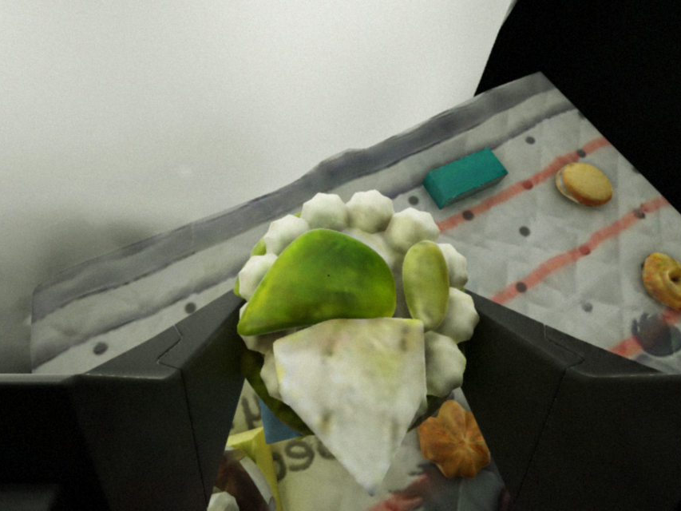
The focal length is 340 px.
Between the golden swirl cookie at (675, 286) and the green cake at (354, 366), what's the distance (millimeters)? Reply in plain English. 315 mm or so.
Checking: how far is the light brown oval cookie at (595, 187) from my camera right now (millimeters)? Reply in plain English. Somewhere near 297 mm.
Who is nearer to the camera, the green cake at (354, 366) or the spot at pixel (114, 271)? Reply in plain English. The green cake at (354, 366) is closest.
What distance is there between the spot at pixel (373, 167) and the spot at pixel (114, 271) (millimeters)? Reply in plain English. Roughly 220 mm.
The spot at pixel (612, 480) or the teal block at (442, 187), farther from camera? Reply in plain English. The teal block at (442, 187) is further.
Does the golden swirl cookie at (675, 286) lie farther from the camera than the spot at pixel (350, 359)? yes
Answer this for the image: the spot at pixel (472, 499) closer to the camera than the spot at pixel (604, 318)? yes
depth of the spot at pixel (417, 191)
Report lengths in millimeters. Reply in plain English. Roughly 292 mm.
